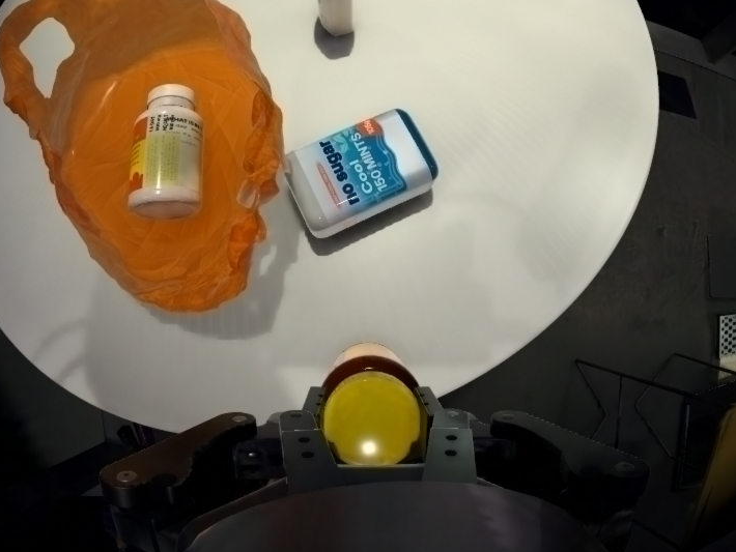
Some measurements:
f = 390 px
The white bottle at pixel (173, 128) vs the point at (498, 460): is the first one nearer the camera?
No
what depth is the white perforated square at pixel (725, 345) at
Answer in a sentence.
Looking through the camera, the white perforated square at pixel (725, 345) is about 1260 millimetres away.
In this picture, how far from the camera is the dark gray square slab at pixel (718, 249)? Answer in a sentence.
The range from the camera to the dark gray square slab at pixel (718, 249) is 1308 millimetres.
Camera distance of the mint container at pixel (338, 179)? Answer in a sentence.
The scene depth at the mint container at pixel (338, 179) is 243 millimetres.
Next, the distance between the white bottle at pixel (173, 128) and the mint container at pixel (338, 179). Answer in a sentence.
The white bottle at pixel (173, 128) and the mint container at pixel (338, 179) sit about 123 millimetres from each other.
